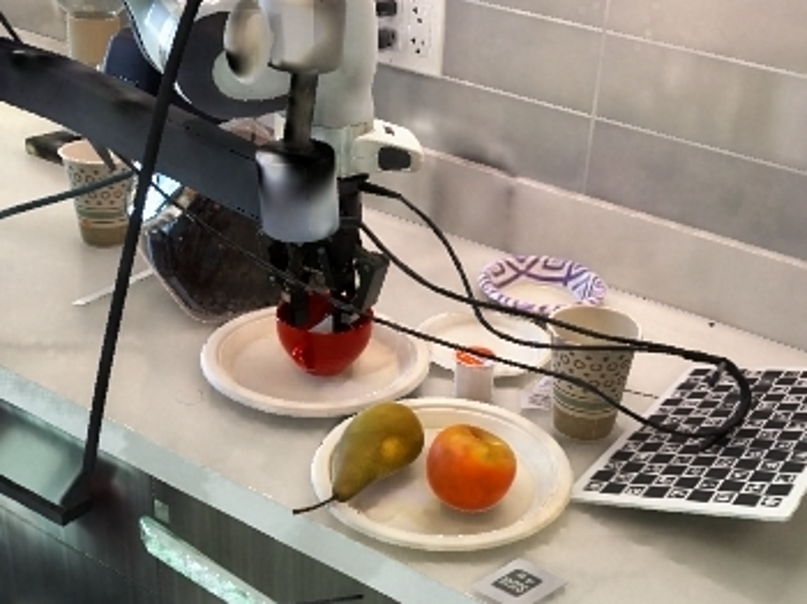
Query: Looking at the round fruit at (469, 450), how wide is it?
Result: approx. 7.3 cm
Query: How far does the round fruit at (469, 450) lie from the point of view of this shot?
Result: approx. 83.0 cm
